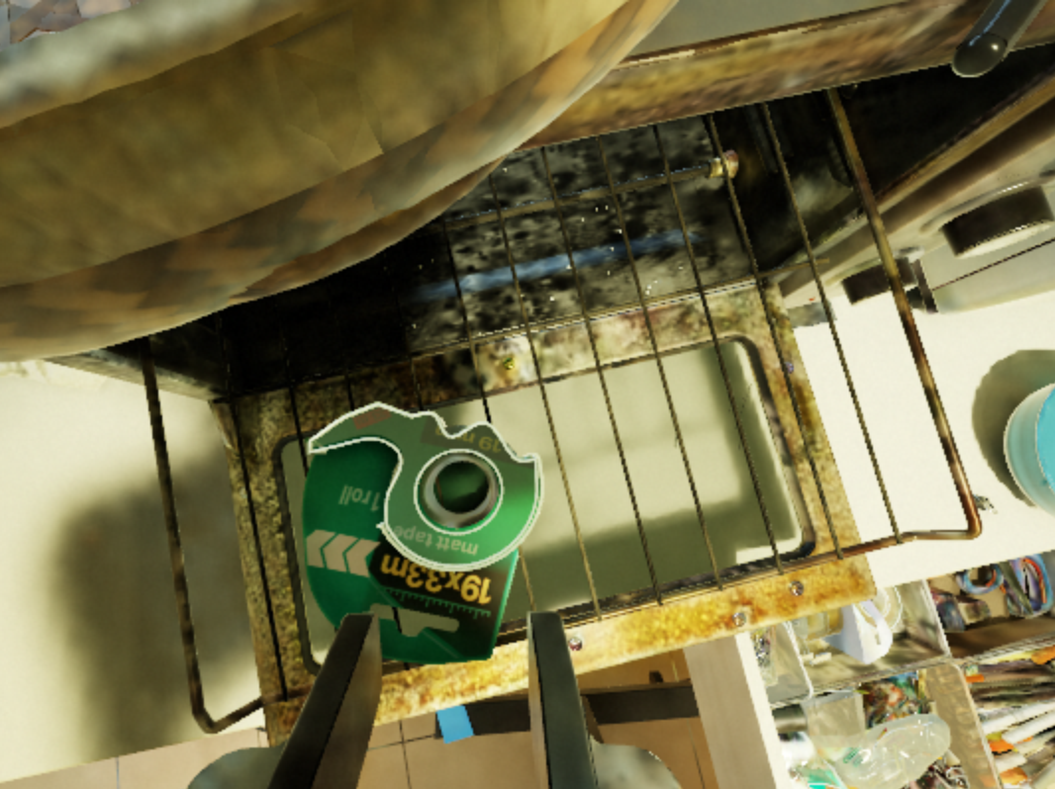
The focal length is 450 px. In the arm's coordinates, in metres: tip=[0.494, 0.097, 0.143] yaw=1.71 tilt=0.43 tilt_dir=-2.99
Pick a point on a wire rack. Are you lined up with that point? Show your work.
Wire rack: at (143, 350)
Going straight down, the gripper lands at: (476, 563)
Offset right in the image ~ -0.135 m
Offset up in the image ~ 0.087 m
Image right, in the arm's axes = (cos(yaw), sin(yaw)) = (cos(1.71), sin(1.71)) = (-0.139, 0.990)
Image up, in the arm's axes = (-sin(yaw), cos(yaw)) = (-0.990, -0.139)
Move = offset right * image right + offset up * image up = -0.135 * (-0.139, 0.990) + 0.087 * (-0.990, -0.139) = (-0.067, -0.146) m
Goal = tip + move = (0.494, 0.097) + (-0.067, -0.146) = (0.427, -0.049) m
Length of the move = sqrt((-0.067)**2 + (-0.146)**2) = 0.161 m
Lined up (within 0.02 m)? 0.161 >= 0.02, so no
